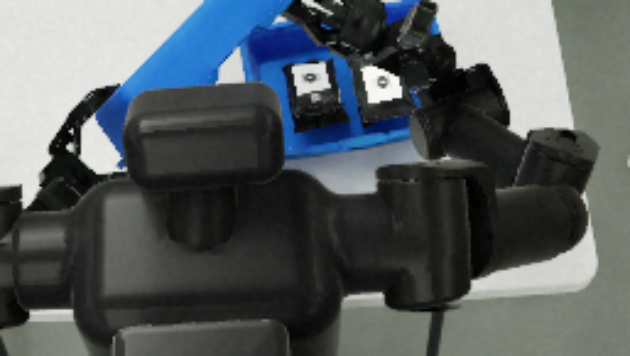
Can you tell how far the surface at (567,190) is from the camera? 147 cm
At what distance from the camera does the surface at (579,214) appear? 145 cm
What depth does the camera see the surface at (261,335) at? 107 cm
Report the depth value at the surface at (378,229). 124 cm
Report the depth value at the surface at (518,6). 219 cm
